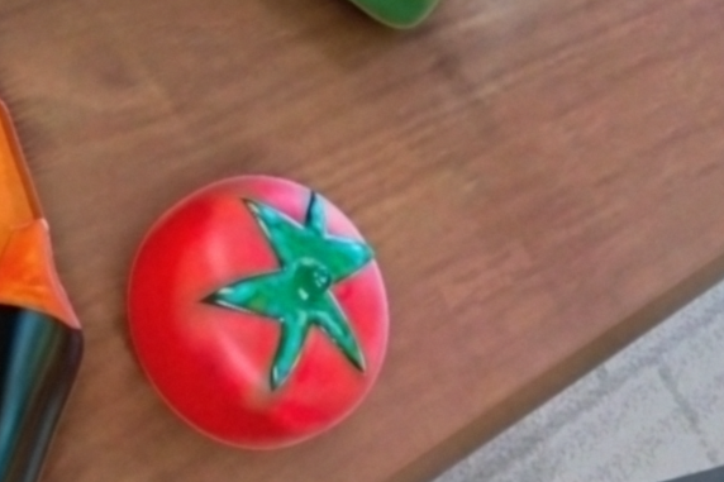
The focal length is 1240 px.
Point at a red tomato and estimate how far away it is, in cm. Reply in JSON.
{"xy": [215, 276], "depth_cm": 25.0}
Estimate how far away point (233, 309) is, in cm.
24.9
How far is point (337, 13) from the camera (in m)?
0.343
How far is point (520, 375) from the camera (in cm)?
33.7
